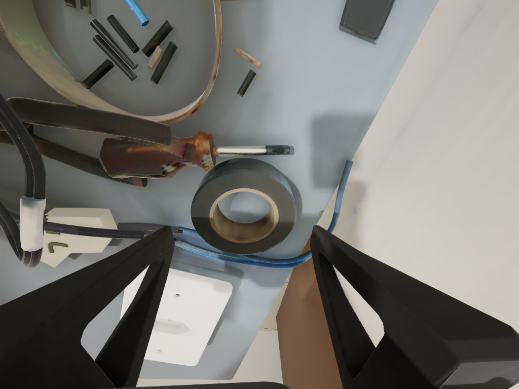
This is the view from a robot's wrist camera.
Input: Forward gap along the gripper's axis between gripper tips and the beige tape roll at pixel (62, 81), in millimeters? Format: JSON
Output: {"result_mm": 20}
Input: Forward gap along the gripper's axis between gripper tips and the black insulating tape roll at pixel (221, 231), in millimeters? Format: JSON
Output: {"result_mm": 15}
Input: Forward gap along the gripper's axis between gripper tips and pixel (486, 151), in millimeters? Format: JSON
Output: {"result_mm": 137}
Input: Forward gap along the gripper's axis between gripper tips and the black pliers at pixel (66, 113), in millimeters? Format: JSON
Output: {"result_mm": 12}
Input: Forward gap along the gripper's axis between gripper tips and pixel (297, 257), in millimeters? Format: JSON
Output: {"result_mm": 29}
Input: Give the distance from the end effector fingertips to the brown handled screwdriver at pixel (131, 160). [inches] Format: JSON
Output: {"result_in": 2.6}
